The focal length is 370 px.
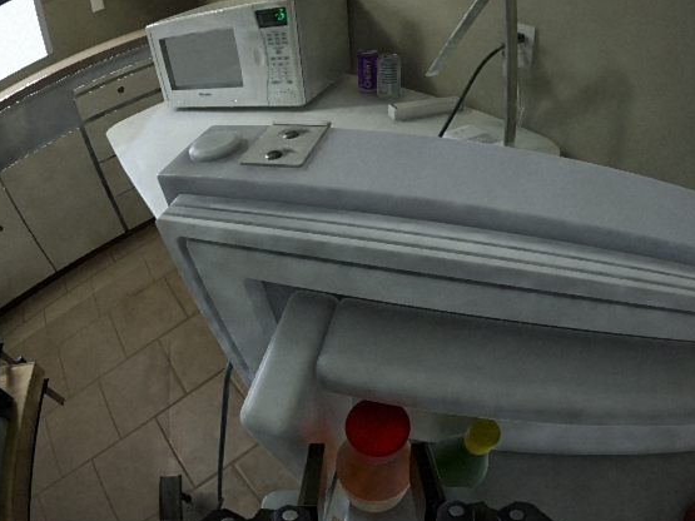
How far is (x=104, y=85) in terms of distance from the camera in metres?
1.208

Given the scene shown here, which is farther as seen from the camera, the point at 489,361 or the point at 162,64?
the point at 162,64

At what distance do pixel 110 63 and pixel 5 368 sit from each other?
1347 millimetres

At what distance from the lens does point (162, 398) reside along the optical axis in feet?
3.655

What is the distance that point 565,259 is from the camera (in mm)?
108

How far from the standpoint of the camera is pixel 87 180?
1.376 meters

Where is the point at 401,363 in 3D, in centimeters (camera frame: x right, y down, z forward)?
(2.1, 4.0, 13.8)

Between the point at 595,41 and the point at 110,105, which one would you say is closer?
the point at 595,41

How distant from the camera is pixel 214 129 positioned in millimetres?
171

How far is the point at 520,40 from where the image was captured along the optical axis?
2.162 ft

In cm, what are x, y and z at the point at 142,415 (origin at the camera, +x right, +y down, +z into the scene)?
(-71.2, 53.4, 106.6)

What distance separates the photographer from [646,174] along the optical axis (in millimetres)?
615

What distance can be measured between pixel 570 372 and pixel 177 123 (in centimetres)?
113.2

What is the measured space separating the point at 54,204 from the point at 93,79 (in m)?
0.591

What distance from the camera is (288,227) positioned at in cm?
12.7

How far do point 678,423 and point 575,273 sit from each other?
4.23 inches

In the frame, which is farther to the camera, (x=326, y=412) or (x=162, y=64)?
(x=162, y=64)
